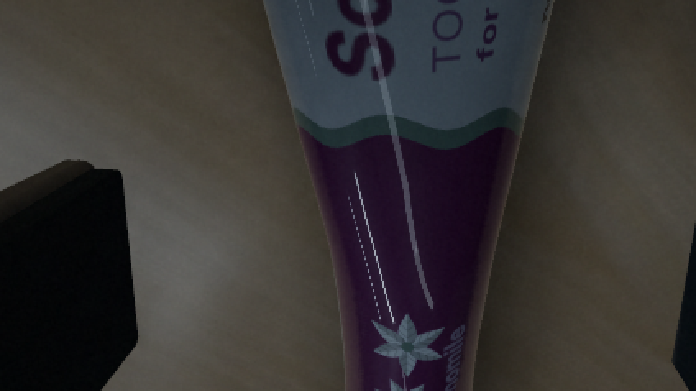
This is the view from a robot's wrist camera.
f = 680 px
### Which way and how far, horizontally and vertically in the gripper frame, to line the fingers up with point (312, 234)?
20 mm left, 16 mm down

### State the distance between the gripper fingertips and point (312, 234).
approx 57 mm

